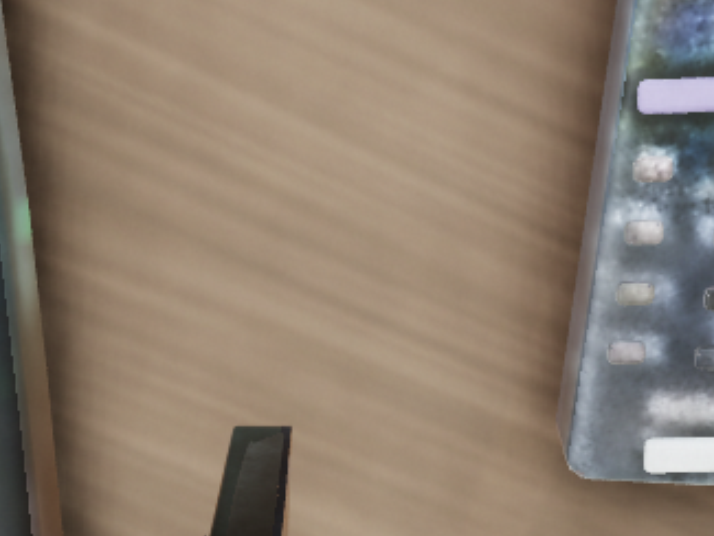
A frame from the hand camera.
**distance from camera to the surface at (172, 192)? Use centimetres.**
21 centimetres from the camera.

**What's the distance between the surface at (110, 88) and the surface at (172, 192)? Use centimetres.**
roughly 2 centimetres

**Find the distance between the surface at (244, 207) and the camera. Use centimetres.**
Maybe 21 centimetres.

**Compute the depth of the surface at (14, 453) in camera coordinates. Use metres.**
Looks like 0.19 metres.

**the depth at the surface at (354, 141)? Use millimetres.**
That's 204 millimetres.

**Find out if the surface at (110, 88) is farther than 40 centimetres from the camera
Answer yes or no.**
No.

